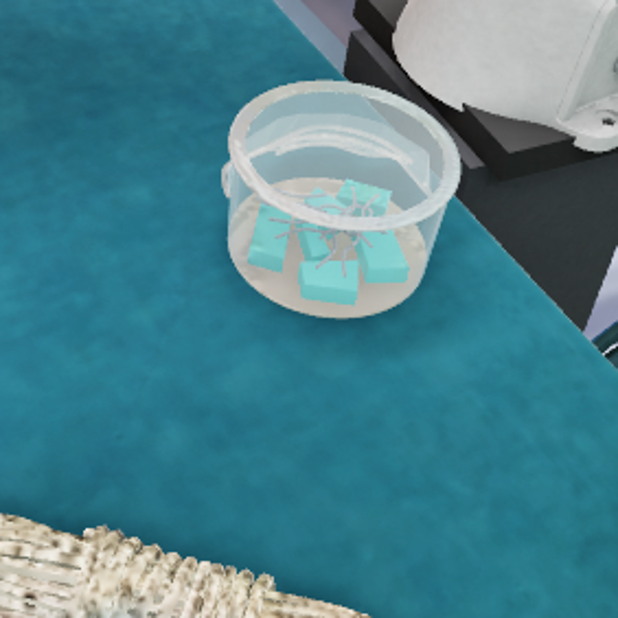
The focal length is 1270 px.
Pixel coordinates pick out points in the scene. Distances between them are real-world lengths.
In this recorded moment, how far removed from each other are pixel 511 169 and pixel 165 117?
192 mm

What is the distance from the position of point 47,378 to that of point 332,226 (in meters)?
0.140

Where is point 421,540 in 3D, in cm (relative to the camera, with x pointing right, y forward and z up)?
(4.5, 52.4, -9.2)

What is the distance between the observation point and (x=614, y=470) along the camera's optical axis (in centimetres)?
56.3

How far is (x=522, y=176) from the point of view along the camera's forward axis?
2.297ft

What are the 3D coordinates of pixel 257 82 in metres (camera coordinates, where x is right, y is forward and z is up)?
(-0.030, 0.726, 0.131)

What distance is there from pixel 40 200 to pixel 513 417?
254 mm

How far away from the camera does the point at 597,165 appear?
753mm

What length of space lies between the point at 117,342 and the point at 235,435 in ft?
0.236

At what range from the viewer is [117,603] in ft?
1.468

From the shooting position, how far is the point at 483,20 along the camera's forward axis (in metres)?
0.680

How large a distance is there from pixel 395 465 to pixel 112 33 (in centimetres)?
33.6

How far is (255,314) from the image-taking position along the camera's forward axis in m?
0.598

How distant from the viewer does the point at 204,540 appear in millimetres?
510

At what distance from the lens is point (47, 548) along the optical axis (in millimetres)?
460

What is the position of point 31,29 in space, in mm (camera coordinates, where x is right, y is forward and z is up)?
(-163, 734, 164)

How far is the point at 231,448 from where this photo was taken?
543 millimetres

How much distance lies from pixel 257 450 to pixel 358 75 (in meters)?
0.321
